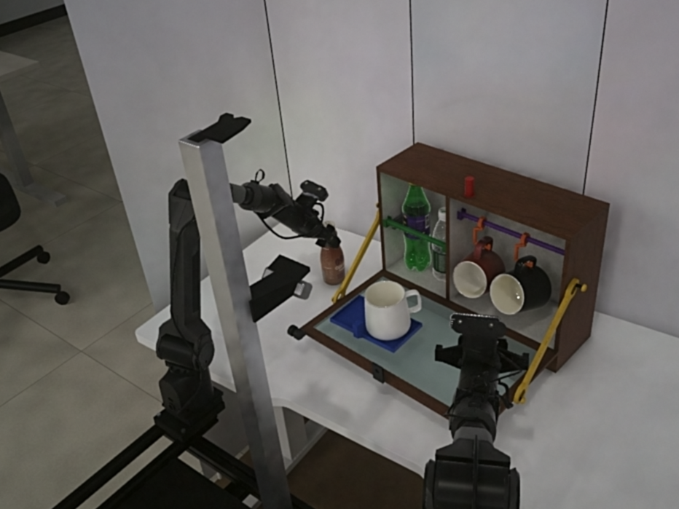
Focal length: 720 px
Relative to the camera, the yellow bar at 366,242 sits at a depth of 1.62 m.
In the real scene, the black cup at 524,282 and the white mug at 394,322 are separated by 0.27 m, point to point.
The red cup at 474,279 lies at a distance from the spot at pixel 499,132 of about 0.32 m.
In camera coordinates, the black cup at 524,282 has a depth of 1.40 m.
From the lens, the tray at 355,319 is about 1.55 m away.
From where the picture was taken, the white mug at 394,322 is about 1.45 m away.
